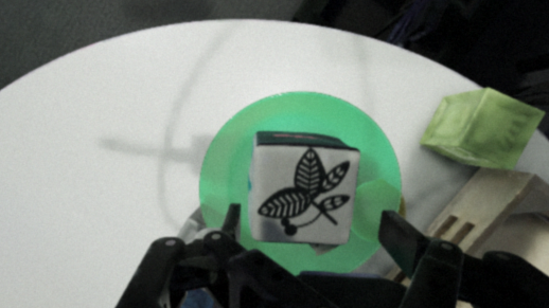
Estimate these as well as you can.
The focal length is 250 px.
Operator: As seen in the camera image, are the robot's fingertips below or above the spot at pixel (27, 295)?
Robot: above
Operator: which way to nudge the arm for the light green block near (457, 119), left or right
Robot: right
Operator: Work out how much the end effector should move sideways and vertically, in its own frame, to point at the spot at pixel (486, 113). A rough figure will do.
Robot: 16 cm right, 6 cm up
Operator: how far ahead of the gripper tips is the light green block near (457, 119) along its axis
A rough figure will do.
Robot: 8 cm
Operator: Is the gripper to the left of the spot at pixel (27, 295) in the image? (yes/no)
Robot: no
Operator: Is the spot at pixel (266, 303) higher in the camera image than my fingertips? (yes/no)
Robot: no
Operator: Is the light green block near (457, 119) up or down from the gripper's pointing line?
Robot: up
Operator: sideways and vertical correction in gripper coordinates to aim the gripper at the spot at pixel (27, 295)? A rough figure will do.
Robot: 31 cm left, 16 cm down
